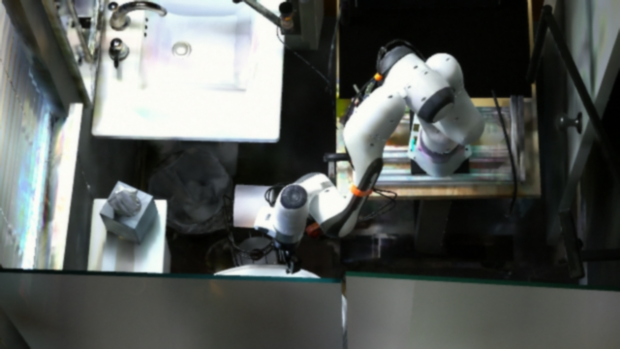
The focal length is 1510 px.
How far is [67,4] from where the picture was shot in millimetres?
3872

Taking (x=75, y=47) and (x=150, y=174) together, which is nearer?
(x=75, y=47)

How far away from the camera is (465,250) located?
496.6 cm

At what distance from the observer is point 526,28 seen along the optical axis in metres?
4.61

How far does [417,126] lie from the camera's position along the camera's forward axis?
4.39 meters

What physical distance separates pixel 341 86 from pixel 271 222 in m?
0.75

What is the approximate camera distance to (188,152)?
4.99 metres

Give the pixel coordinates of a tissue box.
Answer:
(136, 233)

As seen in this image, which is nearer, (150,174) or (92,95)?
(92,95)

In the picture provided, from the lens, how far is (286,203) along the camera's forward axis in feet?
12.57

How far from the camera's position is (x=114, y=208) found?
4.20 m

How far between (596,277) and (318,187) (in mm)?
1289

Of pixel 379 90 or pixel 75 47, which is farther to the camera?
pixel 75 47

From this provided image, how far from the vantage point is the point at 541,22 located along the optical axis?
4.20 metres

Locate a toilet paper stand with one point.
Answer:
(232, 245)

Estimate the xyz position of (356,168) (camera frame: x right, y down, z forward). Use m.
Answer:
(0.116, -0.016, 3.803)

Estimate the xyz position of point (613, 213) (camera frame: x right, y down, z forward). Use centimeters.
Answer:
(89.9, 11.6, 446.7)

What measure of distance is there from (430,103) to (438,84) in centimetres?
5.5

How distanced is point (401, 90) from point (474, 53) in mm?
884
